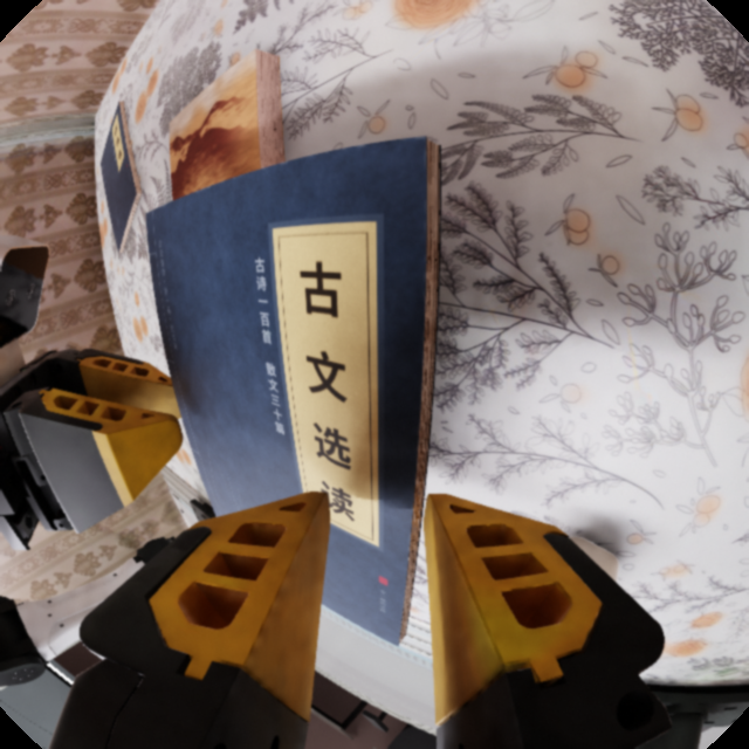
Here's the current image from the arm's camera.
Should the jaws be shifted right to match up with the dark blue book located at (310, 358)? no
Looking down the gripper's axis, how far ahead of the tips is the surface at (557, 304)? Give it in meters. Estimated 0.055 m.
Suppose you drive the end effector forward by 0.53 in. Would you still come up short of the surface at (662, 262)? yes
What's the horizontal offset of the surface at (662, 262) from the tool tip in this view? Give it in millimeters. For the surface at (662, 262): 103 mm to the right.
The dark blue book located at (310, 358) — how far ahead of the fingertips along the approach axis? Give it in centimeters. I'd say 1.2 cm.
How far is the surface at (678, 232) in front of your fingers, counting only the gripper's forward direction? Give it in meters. I'd say 0.031 m.
